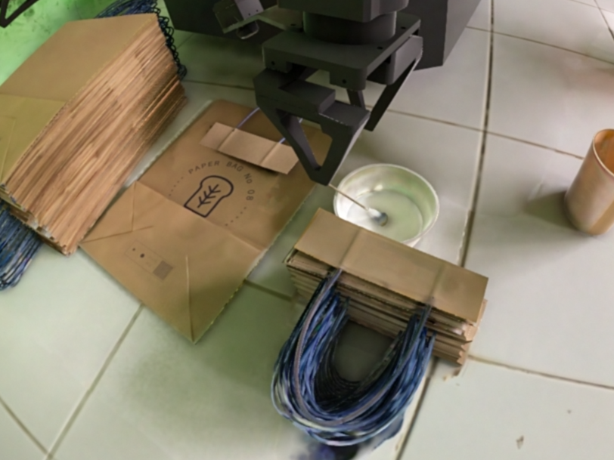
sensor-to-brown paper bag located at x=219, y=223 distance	45 centimetres.
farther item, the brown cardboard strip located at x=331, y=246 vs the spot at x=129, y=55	The spot at x=129, y=55.
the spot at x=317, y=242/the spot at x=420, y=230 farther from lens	The spot at x=420, y=230.
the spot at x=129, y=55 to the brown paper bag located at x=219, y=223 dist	26 centimetres.
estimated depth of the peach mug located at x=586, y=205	35 centimetres.
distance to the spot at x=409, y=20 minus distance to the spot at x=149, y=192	-27 centimetres.
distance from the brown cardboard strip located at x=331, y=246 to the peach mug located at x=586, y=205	30 centimetres.
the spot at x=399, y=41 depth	20 centimetres.
